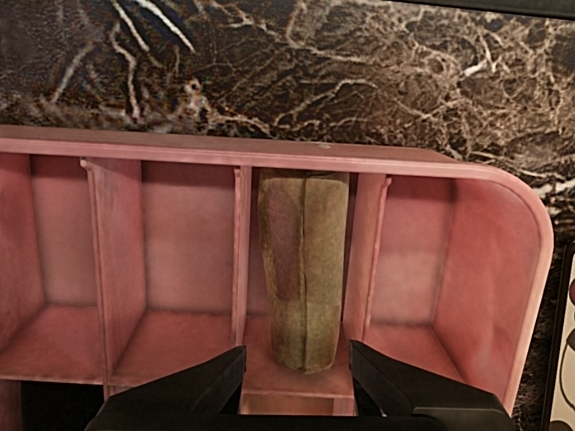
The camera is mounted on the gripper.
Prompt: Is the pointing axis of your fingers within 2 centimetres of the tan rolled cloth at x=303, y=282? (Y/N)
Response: Y

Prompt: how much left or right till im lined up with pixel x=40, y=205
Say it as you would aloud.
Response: left by fourteen centimetres

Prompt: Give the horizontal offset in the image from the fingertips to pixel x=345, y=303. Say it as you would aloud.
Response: right by three centimetres

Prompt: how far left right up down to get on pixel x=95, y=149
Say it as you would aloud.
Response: left by seven centimetres / up by seven centimetres

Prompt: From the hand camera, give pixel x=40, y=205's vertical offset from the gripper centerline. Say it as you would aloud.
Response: up by three centimetres

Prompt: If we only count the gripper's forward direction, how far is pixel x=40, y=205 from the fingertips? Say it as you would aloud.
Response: eleven centimetres

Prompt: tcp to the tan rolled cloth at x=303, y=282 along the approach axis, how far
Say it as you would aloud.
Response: five centimetres

